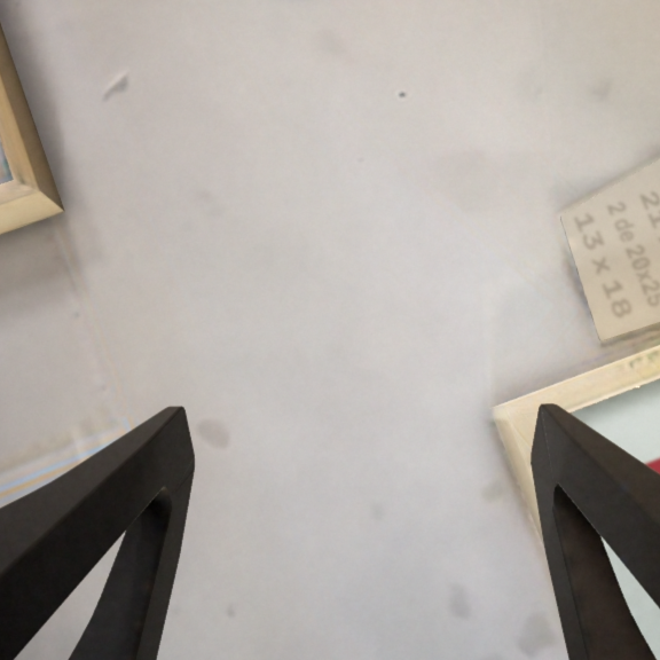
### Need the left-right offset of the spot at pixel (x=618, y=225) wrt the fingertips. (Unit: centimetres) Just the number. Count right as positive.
+8.9

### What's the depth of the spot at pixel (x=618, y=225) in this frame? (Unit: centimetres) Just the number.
22.7

